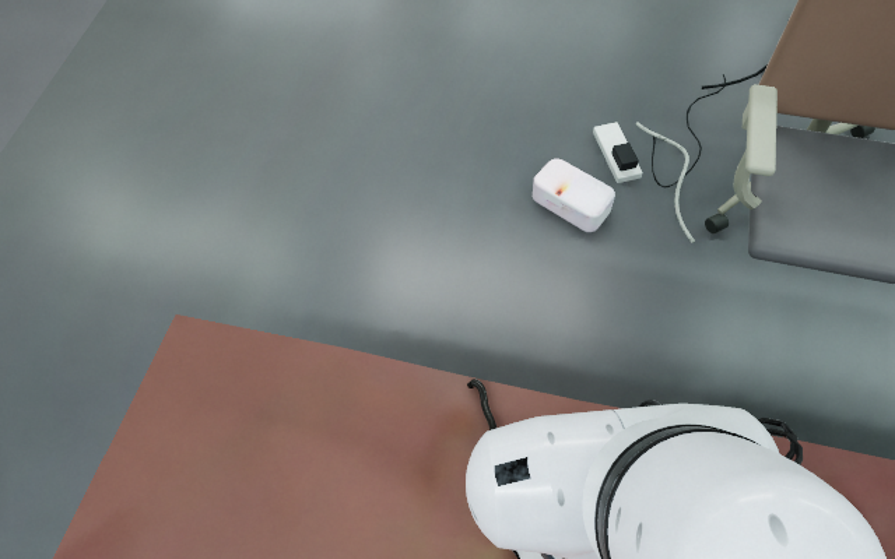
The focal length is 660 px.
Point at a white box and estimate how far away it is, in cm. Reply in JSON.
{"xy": [596, 201], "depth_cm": 189.3}
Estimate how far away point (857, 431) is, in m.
1.62
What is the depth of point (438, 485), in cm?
89.6
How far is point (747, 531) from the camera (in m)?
0.26
